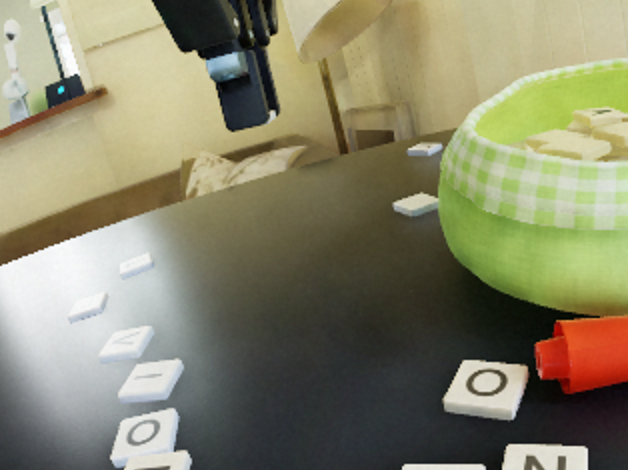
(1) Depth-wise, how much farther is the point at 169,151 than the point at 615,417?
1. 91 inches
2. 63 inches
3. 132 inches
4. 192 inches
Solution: 2
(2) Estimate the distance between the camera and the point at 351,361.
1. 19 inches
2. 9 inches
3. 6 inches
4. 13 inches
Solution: 3
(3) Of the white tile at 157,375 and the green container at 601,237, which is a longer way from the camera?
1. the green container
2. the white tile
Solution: 2
